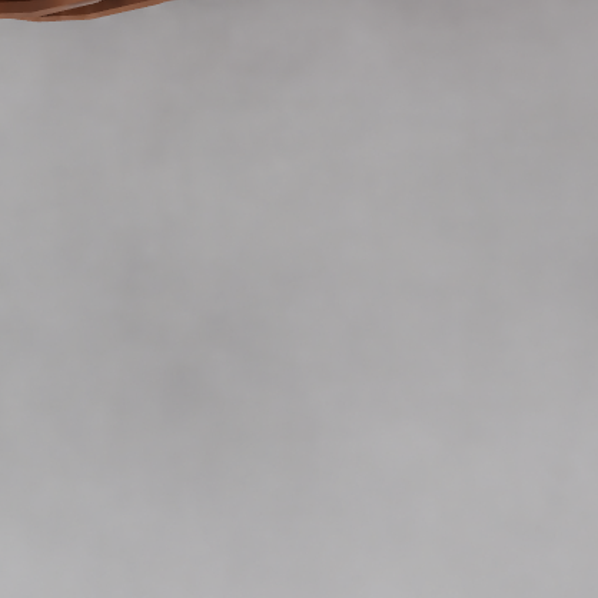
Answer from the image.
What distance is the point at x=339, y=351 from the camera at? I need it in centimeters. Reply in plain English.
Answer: Close to 22.2 cm.
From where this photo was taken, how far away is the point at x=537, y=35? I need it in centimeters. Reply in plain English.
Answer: Around 21.6 cm.
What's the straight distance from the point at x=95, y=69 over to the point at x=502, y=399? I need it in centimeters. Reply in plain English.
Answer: Straight line: 7.8 cm.
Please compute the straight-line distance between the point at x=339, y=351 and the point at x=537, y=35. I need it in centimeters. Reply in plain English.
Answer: Approximately 5.5 cm.
